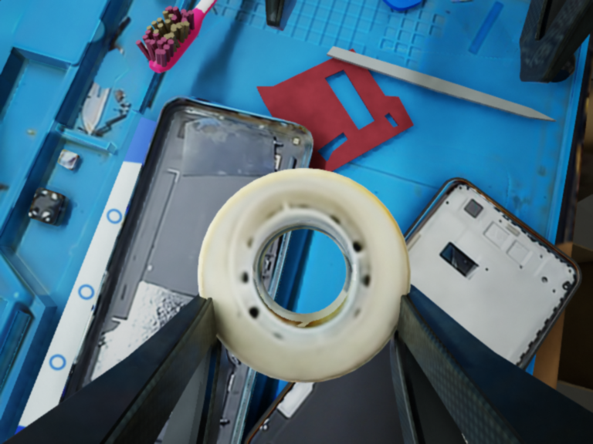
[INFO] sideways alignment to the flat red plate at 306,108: Right 0.3 centimetres.
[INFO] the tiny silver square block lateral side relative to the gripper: Left.
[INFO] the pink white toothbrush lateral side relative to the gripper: Left.
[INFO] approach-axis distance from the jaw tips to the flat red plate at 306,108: 12.3 centimetres.
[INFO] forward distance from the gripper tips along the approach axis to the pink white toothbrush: 11.9 centimetres.
